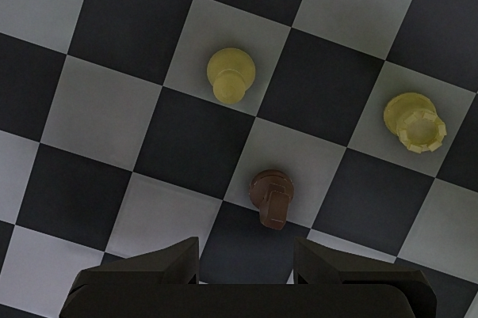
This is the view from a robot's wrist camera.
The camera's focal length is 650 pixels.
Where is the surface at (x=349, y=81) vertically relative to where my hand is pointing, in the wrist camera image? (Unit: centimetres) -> 4.9 up
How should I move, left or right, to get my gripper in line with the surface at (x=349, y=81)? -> right
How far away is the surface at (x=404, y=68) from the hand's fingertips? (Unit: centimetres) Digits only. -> 9.0
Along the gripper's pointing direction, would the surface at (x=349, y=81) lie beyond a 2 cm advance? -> yes
